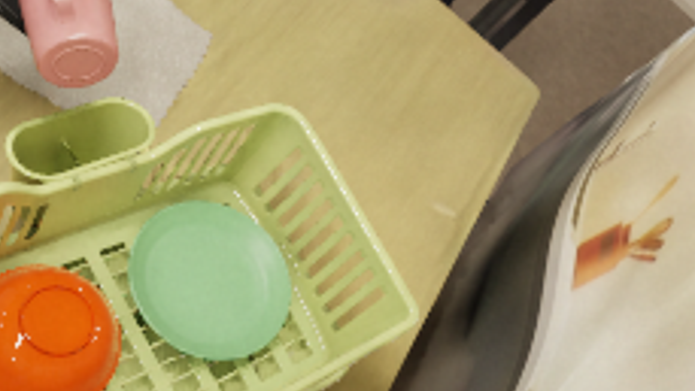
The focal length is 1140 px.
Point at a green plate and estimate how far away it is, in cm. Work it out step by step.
Position in the image: (213, 304)
Edges: (148, 219), (269, 340)
Apparent size = √((269 − 148)² + (340 − 219)²) = 171 px
Real size ≈ 17.8 cm
Distance from the camera = focal length × real size / apparent size = 1140 × 17.8 / 171 = 118.7 cm
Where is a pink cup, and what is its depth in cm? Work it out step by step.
Position in the image: (83, 59)
Edges: (24, 28), (112, 10)
Apparent size = √((112 − 24)² + (28 − 10)²) = 90 px
Real size ≈ 7.3 cm
Distance from the camera = focal length × real size / apparent size = 1140 × 7.3 / 90 = 92.5 cm
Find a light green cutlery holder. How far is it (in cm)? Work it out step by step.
Position in the image: (107, 116)
Edges: (12, 167), (154, 124)
Apparent size = √((154 − 12)² + (167 − 124)²) = 148 px
Real size ≈ 14.6 cm
Distance from the camera = focal length × real size / apparent size = 1140 × 14.6 / 148 = 112.5 cm
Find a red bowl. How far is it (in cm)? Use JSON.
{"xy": [37, 356], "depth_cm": 102.2}
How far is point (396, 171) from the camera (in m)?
1.508
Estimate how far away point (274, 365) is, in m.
1.217
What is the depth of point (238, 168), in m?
1.269
